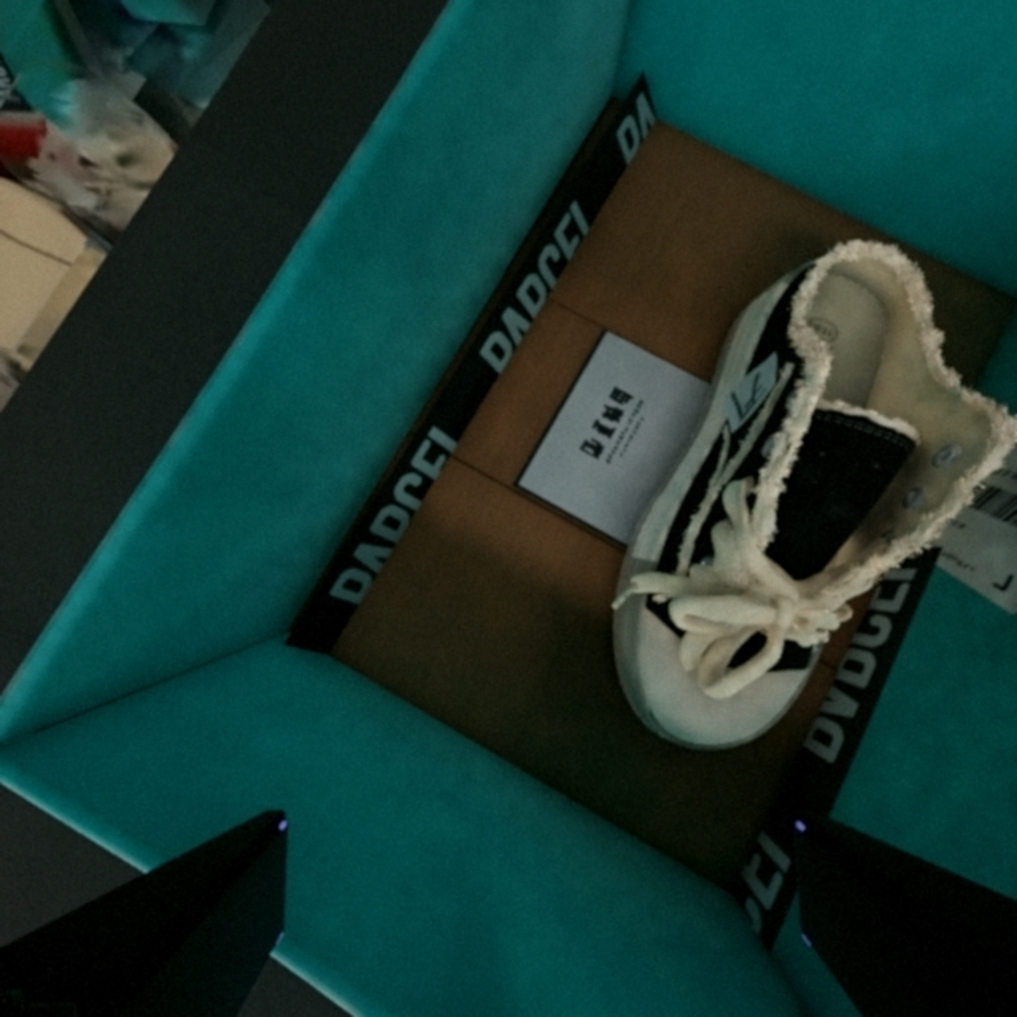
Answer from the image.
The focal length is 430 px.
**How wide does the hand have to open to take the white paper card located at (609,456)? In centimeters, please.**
7.6 cm.

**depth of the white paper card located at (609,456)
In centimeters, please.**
25.5 cm.

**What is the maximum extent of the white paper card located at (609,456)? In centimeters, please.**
11.0 cm.

